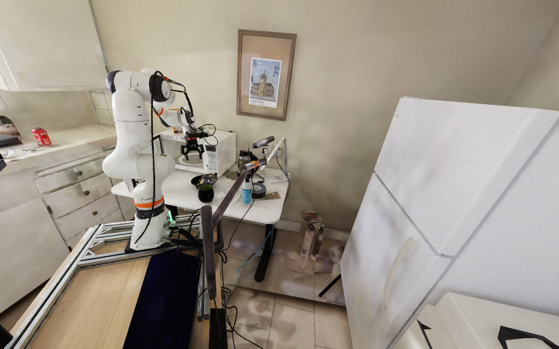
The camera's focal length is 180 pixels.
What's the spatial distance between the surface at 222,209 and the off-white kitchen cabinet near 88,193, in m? 1.6 m
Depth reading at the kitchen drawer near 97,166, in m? 1.5 m
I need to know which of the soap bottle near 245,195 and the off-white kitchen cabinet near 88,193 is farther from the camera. The off-white kitchen cabinet
